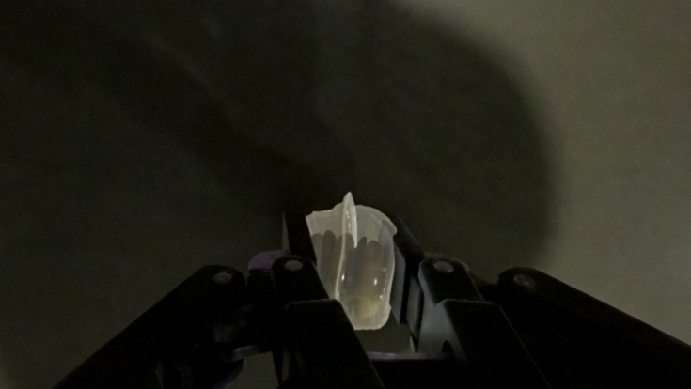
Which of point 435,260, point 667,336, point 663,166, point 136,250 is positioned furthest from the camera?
point 663,166

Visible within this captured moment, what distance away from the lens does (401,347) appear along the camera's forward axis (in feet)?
0.69

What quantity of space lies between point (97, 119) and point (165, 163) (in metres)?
0.03

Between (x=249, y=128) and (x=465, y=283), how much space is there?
3.51 inches

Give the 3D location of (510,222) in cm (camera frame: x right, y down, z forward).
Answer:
(6.2, 1.0, 19.8)

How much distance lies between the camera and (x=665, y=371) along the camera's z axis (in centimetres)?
10.3

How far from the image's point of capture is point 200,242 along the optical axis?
0.588 feet

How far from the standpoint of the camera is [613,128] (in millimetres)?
191

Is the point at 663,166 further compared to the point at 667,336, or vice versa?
the point at 663,166

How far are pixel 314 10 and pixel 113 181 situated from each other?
9.6 centimetres

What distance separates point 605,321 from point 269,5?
0.13 meters

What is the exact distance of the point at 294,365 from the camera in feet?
0.34

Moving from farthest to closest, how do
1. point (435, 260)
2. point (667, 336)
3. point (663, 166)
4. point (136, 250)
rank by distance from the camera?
point (663, 166)
point (136, 250)
point (435, 260)
point (667, 336)

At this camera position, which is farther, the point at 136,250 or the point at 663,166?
the point at 663,166

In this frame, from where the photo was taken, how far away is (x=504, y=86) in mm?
179

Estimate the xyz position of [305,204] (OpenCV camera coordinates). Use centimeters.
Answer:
(-1.7, 0.3, 18.1)

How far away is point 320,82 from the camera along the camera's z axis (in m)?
0.17

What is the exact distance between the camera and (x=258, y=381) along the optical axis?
0.674ft

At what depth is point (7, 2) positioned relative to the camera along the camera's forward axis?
138 mm

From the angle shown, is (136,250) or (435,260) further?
(136,250)

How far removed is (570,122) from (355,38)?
85mm

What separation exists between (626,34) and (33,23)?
0.20 m

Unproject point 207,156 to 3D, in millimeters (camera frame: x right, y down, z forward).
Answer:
(-52, -14, 168)
